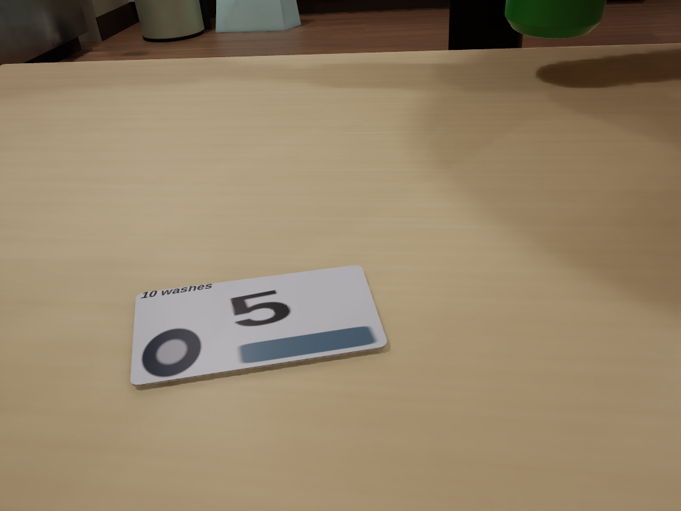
Prompt: Estimate how far from the lens the white card located at (331,322) is. Use a full sentence.
Response: From where the picture was taken, the white card located at (331,322) is about 202 millimetres away.

Prompt: What depth would a depth sensor at the camera report for the point at (52,498)? Use a full sentence.
Response: Relative to the camera, the point at (52,498) sits at a depth of 153 millimetres.

Prompt: Which is further off, the point at (259,364) or the point at (333,271)? Use a full sentence.
Response: For the point at (259,364) versus the point at (333,271), the deeper object is the point at (333,271).

Prompt: How far does the camera sit from the point at (529,434)? Use a full sentence.
Response: The estimated depth of the point at (529,434) from the camera is 160 millimetres.

Prompt: Next, the distance between the point at (238,508) and the white card located at (331,322). Use a full sentence.
Response: Measured point to point, the point at (238,508) and the white card located at (331,322) are 71 millimetres apart.

Prompt: What distance is the point at (238,508) from the camera at? Use a full sentence.
Response: The z-distance from the camera to the point at (238,508) is 147 millimetres.

